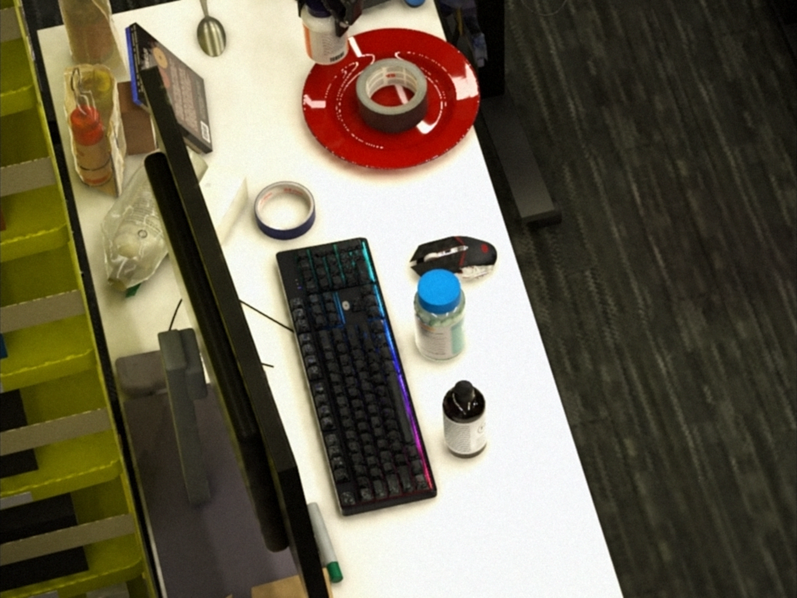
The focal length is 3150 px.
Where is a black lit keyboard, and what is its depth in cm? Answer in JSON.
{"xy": [377, 387], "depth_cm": 431.8}
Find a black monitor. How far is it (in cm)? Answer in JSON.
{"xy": [225, 532], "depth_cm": 422.1}
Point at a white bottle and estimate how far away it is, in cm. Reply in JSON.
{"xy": [321, 47], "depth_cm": 455.1}
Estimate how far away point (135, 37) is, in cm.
452.6
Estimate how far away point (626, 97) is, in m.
5.542
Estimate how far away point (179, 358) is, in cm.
397.4
